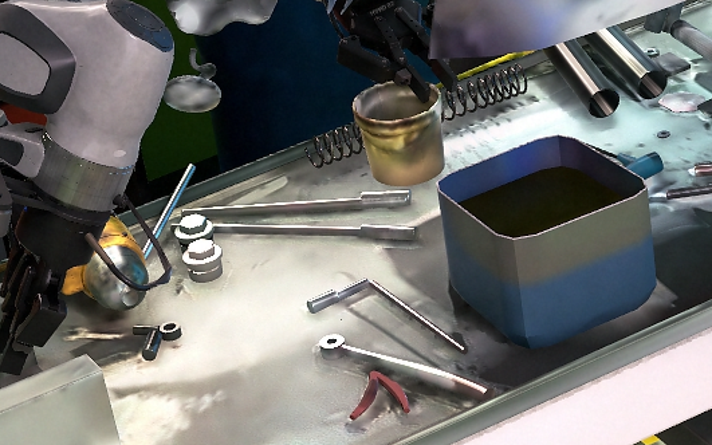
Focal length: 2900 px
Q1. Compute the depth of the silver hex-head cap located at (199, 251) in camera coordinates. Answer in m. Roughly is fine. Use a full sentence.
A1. Relative to the camera, the silver hex-head cap located at (199, 251) sits at a depth of 2.9 m.

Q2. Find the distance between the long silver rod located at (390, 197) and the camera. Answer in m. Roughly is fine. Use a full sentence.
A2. The long silver rod located at (390, 197) appears at a camera distance of 3.0 m.

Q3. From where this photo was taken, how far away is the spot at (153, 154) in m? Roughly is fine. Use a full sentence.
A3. The image puts the spot at (153, 154) at a depth of 4.6 m.

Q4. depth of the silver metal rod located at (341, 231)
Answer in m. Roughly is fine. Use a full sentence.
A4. The silver metal rod located at (341, 231) is at a depth of 2.9 m.

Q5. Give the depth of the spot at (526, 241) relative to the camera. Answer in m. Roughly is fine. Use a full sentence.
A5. The distance from the camera to the spot at (526, 241) is 2.6 m.

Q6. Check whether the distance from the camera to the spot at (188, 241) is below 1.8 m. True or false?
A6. False

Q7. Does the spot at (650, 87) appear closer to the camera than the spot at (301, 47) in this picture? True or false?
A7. True

